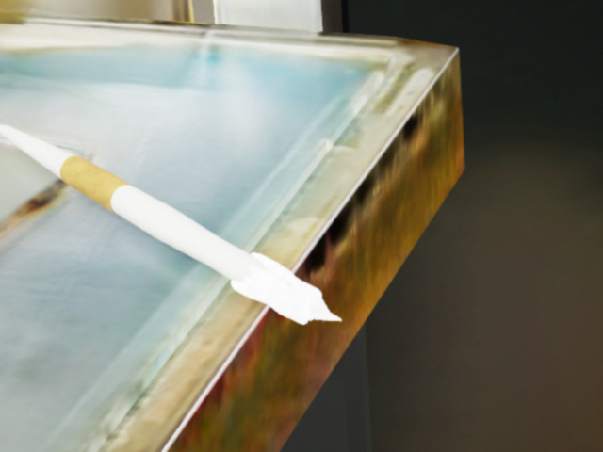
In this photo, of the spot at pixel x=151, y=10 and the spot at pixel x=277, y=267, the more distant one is the spot at pixel x=151, y=10.
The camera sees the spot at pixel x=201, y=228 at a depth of 22.6 inches.
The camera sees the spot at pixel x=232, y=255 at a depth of 22.0 inches.
